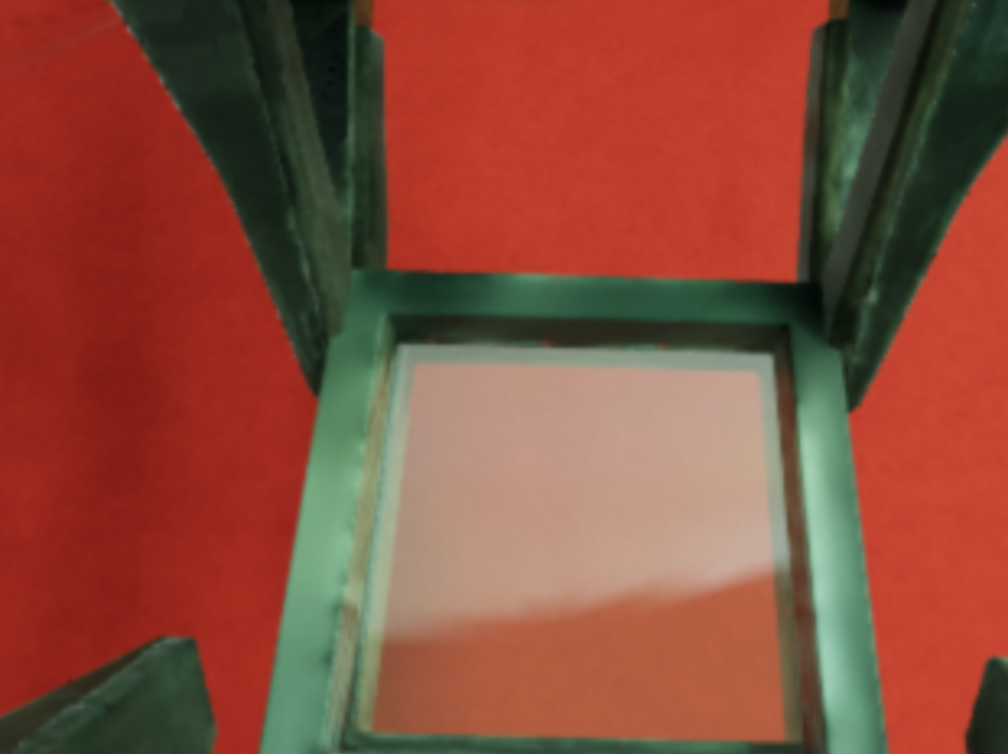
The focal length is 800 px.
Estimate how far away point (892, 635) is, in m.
0.234
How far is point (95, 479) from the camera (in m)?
0.247
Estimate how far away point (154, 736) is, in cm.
8.0
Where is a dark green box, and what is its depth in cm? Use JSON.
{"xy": [648, 459], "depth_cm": 11.0}
